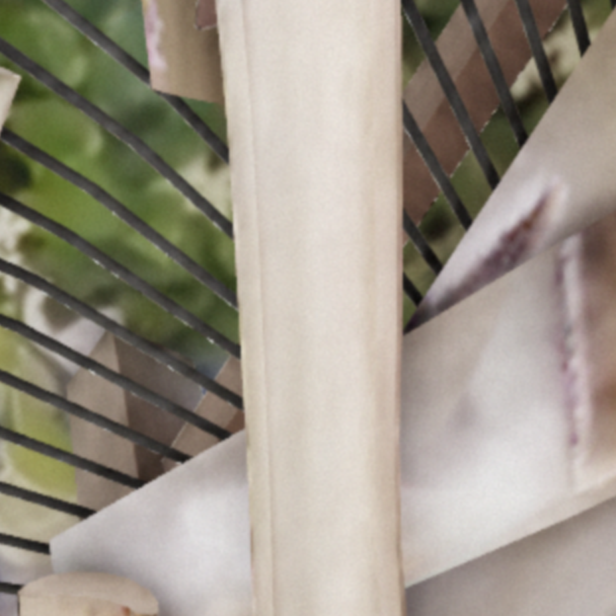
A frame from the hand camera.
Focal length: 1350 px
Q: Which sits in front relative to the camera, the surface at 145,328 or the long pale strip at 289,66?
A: the long pale strip at 289,66
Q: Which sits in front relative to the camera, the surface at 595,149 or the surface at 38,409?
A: the surface at 595,149
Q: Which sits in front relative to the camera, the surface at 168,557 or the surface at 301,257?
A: the surface at 301,257
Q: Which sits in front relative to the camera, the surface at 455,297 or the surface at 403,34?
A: the surface at 455,297
